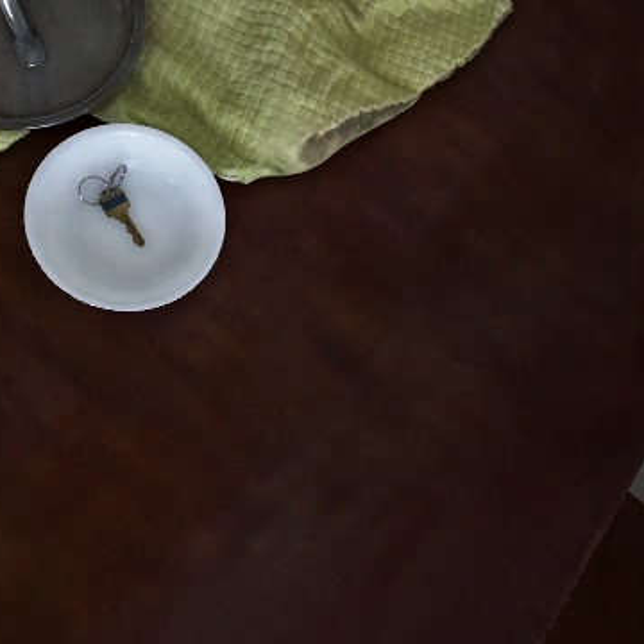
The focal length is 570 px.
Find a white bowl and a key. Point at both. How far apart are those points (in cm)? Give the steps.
White bowl: at (77, 265), depth ≈ 41.7 cm
Key: at (115, 203), depth ≈ 43.2 cm
Offset across the image ≈ 5.4 cm
Depth offset = 43.2 − 41.7 = 1.5 cm
Distance = √(offset across the image² + depth offset²) = √(5.4² + 1.5²) = 5.6 cm
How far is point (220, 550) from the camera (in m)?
0.423
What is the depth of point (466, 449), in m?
0.475
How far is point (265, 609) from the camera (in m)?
0.425
